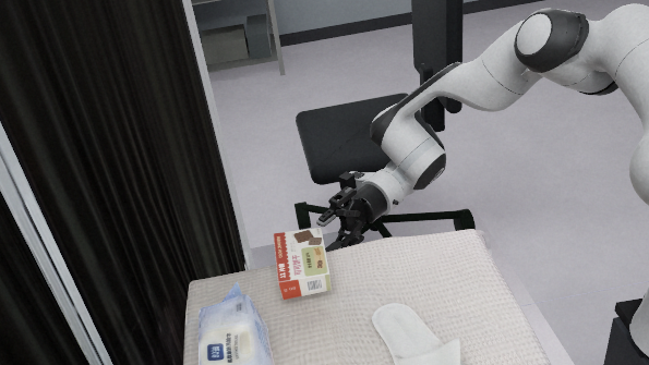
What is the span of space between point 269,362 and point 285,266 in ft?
0.818

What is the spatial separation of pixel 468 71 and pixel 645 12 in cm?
32.7

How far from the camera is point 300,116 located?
2.237m

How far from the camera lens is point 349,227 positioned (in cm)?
129.9

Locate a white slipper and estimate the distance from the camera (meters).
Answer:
(441,360), 0.988 meters

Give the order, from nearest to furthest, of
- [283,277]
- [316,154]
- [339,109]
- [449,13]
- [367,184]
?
[283,277]
[367,184]
[449,13]
[316,154]
[339,109]

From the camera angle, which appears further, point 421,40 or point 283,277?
point 421,40

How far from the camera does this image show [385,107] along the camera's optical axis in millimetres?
2211

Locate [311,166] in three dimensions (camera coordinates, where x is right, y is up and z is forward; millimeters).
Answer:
(-42, 52, 1962)

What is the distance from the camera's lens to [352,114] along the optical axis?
7.191ft

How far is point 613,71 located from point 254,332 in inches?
26.67

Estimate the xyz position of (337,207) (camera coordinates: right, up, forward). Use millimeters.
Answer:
(27, -51, 1256)

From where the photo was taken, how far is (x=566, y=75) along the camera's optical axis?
1.007 meters

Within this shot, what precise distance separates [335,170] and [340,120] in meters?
0.299

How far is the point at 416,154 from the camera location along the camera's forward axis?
1286 millimetres

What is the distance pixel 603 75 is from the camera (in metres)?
1.021

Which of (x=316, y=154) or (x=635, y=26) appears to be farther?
(x=316, y=154)

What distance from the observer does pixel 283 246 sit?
1.223 meters
